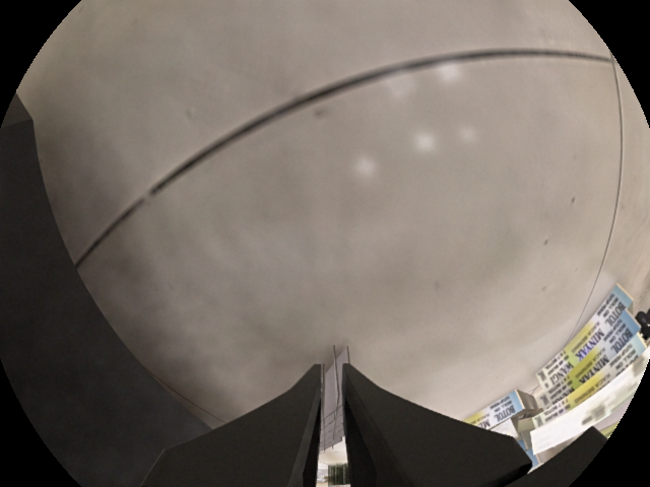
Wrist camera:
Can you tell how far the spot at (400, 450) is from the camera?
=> 1 inch
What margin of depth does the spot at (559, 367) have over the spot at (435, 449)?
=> 5 inches
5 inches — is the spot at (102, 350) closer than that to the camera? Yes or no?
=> Yes
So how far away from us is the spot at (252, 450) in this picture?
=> 1 inch
